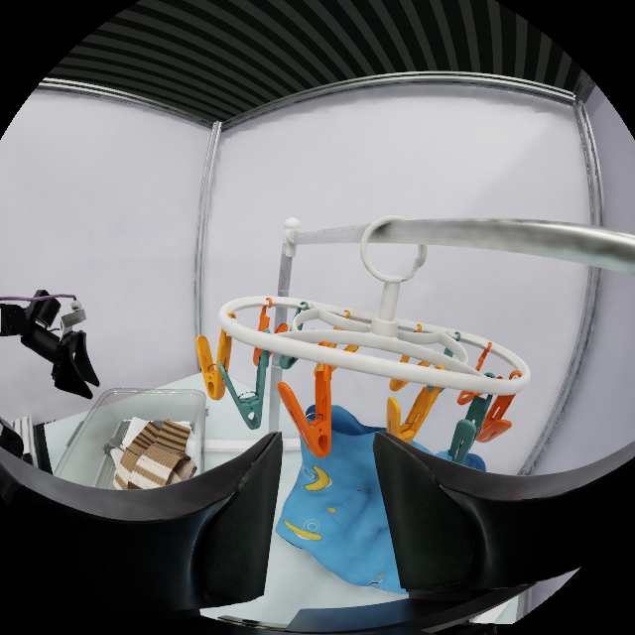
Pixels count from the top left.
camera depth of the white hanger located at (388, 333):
20.8 centimetres
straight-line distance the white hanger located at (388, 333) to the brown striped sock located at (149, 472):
48.5 centimetres
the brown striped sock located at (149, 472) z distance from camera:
33.3 centimetres
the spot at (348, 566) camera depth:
19.6 centimetres
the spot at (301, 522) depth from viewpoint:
25.0 centimetres
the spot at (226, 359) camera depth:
21.3 centimetres
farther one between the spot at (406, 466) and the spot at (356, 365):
The spot at (356, 365)
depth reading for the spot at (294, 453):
54.8 centimetres
